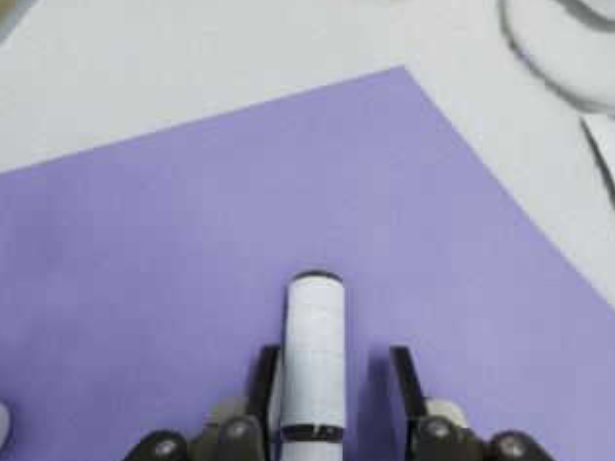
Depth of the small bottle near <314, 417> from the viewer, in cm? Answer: Depth: 14.9 cm.
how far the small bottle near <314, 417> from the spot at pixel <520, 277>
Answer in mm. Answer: Roughly 119 mm.
